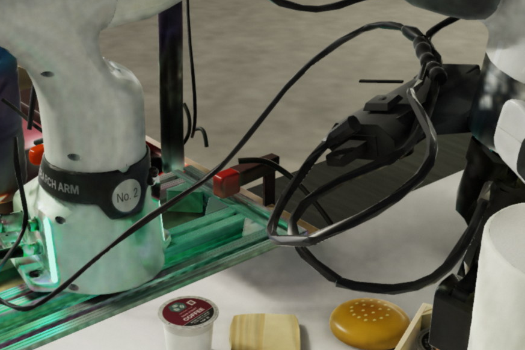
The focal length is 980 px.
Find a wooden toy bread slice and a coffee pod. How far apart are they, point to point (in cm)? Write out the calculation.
Wooden toy bread slice: pixel (280, 340), depth: about 83.2 cm
Coffee pod: pixel (196, 311), depth: about 80.6 cm
Difference across the image: about 7.6 cm
Depth difference = 83.2 - 80.6 = 2.6 cm
Straight-line distance = sqrt(difference across the image^2 + depth difference^2) = sqrt(7.6^2 + 2.6^2) = 8.0 cm
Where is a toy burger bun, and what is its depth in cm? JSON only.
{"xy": [374, 320], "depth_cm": 84.3}
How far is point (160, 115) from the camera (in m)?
1.389
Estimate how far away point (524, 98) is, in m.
0.524
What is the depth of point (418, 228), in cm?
102.8
